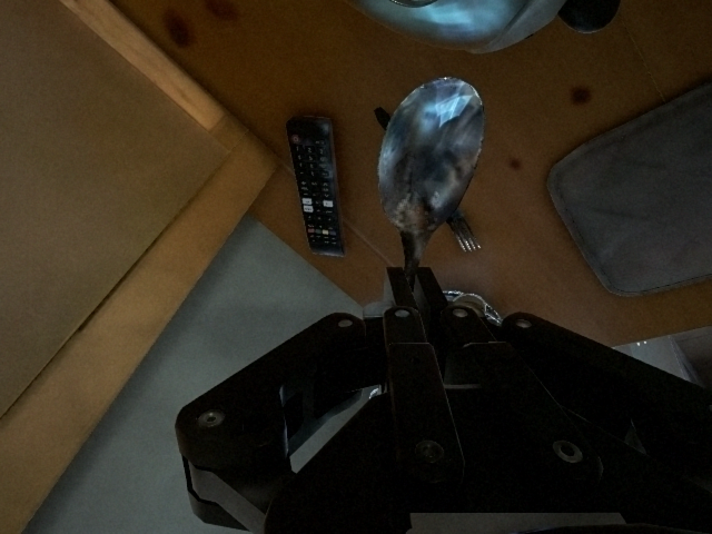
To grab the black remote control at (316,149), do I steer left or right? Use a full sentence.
To reach the black remote control at (316,149), the hand has to go left.
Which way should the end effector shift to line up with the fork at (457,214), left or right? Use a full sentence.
To center on the fork at (457,214), the arm must translate right.
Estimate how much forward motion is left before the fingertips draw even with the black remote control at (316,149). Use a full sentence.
For the fingertips to be even with the black remote control at (316,149), the arm must advance 25.8cm.
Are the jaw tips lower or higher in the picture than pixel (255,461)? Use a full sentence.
In the picture, the jaw tips appear higher than pixel (255,461).
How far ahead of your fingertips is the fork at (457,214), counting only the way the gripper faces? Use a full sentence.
Measured along the approach axis, the fingertips are short of the fork at (457,214) by 26.7cm.
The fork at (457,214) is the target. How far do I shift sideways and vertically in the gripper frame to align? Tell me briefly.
You'd move 9.8cm to the right and 4.4cm down.
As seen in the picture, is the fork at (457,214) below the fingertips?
No.
